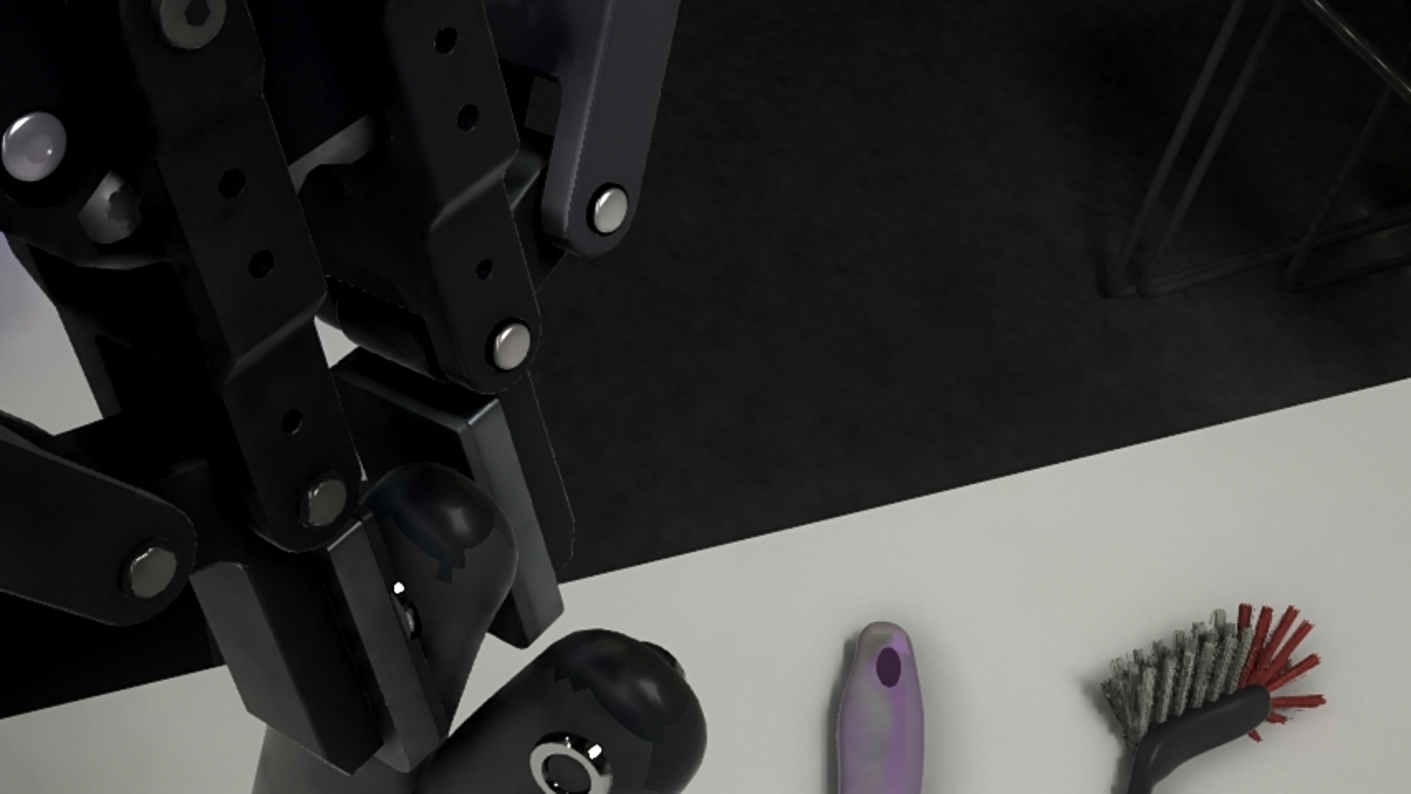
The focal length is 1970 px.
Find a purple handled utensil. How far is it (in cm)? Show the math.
Pixel: (880, 665)
Opposite edges: (840, 707), (923, 707)
Span in pixels = 923 − 840 = 83 px
True span ≈ 2.8 cm
Depth = focal length × true span / span in pixels = 1970 × 2.8 / 83 = 66.5 cm
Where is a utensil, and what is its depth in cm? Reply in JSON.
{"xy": [1189, 705], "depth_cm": 69.0}
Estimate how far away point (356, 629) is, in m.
0.209
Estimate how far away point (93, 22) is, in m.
0.158
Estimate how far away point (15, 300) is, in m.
0.732
